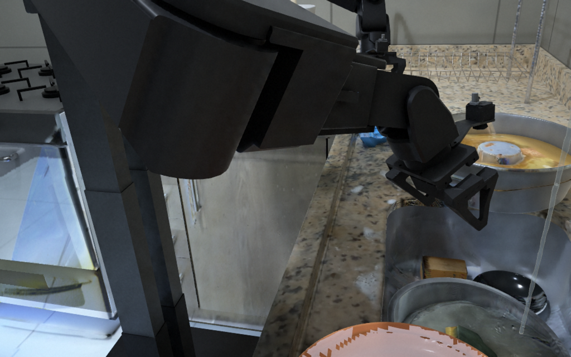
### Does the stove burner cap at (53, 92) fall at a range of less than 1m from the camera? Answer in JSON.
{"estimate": false}

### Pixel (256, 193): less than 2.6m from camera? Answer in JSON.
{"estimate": true}

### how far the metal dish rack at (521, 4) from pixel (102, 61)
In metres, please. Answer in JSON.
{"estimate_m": 1.46}

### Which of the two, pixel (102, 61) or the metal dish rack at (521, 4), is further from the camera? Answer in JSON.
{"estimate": "metal dish rack at (521, 4)"}

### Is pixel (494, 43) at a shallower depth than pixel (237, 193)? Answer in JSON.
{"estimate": false}

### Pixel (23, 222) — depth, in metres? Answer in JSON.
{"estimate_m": 1.52}

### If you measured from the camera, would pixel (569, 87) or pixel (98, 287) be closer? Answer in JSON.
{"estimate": "pixel (569, 87)"}

